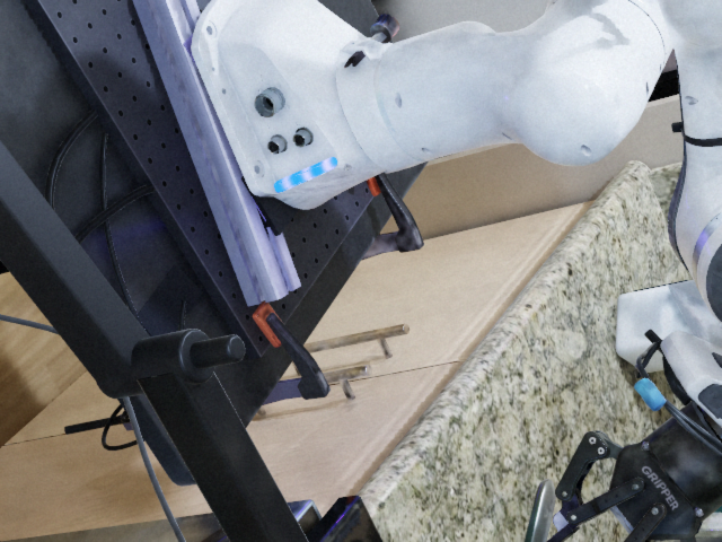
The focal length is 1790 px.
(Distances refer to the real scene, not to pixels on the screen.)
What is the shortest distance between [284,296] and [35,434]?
729 millimetres

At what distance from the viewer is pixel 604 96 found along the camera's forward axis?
1396mm

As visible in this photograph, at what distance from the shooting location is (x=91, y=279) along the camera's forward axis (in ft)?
2.508

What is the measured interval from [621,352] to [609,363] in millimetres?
20

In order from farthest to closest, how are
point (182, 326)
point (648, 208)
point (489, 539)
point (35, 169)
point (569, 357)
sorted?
point (648, 208), point (569, 357), point (489, 539), point (182, 326), point (35, 169)

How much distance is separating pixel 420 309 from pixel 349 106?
0.586 meters

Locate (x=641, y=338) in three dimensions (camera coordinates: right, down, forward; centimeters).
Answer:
(31.3, 7.5, 199.6)

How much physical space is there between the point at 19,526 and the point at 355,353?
0.432m

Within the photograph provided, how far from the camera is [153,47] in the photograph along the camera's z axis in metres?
1.616

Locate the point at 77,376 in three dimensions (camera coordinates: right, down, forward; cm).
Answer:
(-41.6, 15.5, 262.3)

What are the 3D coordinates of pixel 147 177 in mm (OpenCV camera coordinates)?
(-190, -83, 1590)

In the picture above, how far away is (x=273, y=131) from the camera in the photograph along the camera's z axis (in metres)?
1.618

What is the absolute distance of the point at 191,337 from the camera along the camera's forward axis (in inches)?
30.07

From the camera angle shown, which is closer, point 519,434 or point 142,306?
point 142,306

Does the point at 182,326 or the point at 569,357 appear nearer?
the point at 182,326

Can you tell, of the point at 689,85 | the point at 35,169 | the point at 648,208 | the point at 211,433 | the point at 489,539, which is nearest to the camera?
the point at 211,433

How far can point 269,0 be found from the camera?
1630 mm

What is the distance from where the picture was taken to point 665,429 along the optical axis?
1.350m

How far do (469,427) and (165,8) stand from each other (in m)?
0.503

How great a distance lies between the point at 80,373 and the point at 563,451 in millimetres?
974

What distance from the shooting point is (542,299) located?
6.268ft

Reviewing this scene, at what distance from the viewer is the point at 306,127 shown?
1.597 metres

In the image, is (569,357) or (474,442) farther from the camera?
(569,357)
